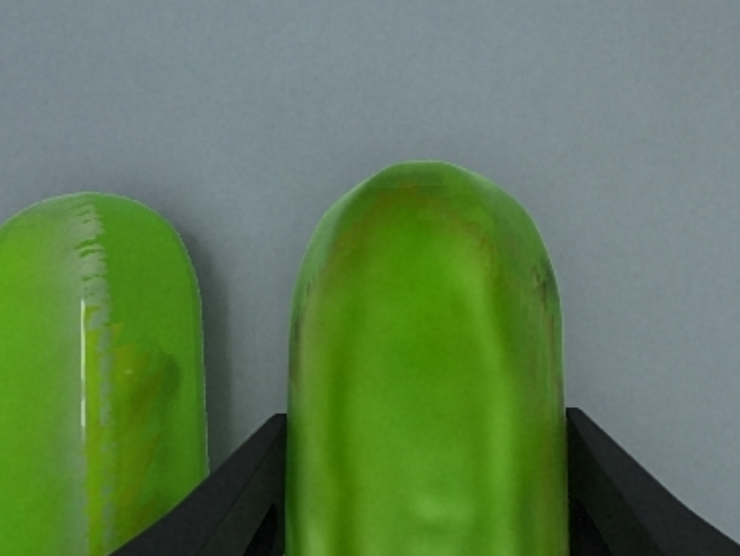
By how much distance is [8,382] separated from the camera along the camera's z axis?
0.399 feet

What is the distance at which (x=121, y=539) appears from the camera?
12.1 cm

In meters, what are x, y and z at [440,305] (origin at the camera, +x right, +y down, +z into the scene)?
(0.010, 0.004, 0.086)

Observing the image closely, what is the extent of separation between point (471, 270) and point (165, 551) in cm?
5.0

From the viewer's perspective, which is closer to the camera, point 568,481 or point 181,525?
point 181,525

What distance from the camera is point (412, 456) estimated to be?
85 mm

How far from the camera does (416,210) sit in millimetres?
91

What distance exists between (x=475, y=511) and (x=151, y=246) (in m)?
0.088

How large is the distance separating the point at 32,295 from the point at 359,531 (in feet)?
0.255

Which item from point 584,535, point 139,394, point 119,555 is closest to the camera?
point 119,555

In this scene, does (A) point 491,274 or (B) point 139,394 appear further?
(B) point 139,394

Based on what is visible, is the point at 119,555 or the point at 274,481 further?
the point at 274,481

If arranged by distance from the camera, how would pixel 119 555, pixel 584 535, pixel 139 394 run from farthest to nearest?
pixel 139 394 > pixel 584 535 > pixel 119 555

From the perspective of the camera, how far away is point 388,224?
9.1 centimetres

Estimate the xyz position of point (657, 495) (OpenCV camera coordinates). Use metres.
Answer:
(0.037, 0.028, 0.075)

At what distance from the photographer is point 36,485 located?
0.119m

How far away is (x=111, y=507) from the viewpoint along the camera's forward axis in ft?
0.395

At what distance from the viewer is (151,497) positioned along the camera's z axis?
0.414 ft

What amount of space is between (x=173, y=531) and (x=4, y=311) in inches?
2.70

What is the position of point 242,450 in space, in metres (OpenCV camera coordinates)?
(-0.019, 0.026, 0.097)

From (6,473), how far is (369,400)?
0.075m

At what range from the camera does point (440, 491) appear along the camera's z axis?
8.4 centimetres

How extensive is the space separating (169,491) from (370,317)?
0.068 m
